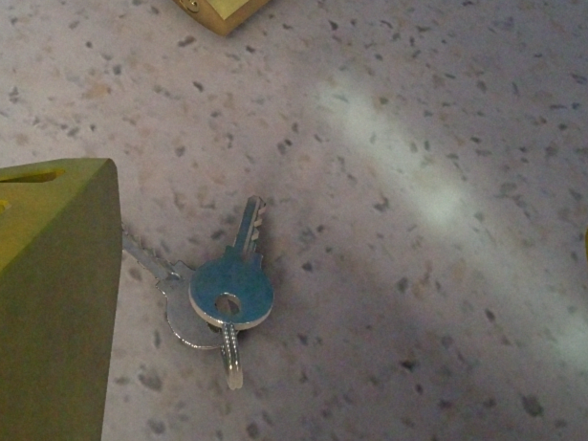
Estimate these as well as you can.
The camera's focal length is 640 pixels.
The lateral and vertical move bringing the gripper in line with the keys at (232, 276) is 1.3 centimetres to the left and 3.4 centimetres down.
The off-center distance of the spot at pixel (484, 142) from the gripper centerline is 4.4 centimetres to the right.
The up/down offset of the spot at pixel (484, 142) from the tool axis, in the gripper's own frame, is 2.5 centimetres down.
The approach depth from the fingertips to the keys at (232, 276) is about 2.6 centimetres.
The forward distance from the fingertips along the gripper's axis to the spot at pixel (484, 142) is 6.1 centimetres.
